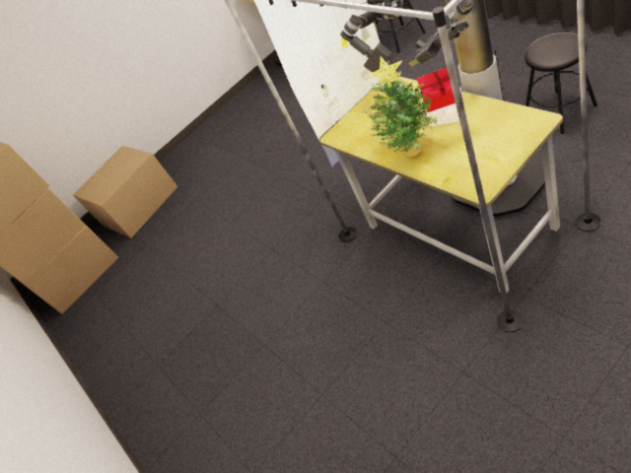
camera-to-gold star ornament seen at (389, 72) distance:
228 cm
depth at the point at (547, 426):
233 cm
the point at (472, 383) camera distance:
256 cm
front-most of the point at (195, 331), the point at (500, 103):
the point at (500, 103)
